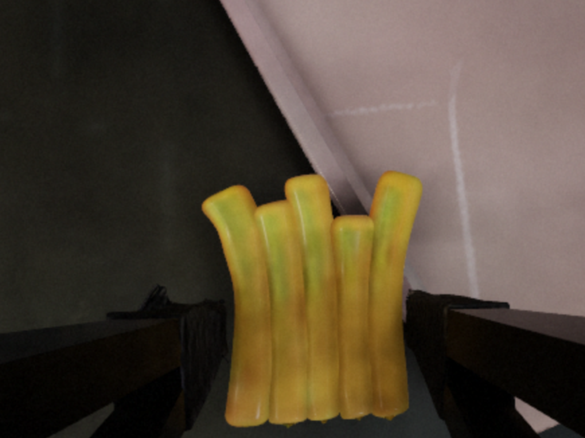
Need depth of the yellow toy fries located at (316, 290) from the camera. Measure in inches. I'd say 4.1 inches.
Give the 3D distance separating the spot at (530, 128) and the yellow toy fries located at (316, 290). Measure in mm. It's about 95 millimeters.
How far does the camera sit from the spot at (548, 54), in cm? 14.2 centimeters or so.
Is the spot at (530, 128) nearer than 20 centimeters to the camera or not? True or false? true
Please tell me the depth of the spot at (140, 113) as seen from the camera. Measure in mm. Looks like 152 millimeters.
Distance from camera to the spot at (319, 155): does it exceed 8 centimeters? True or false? true
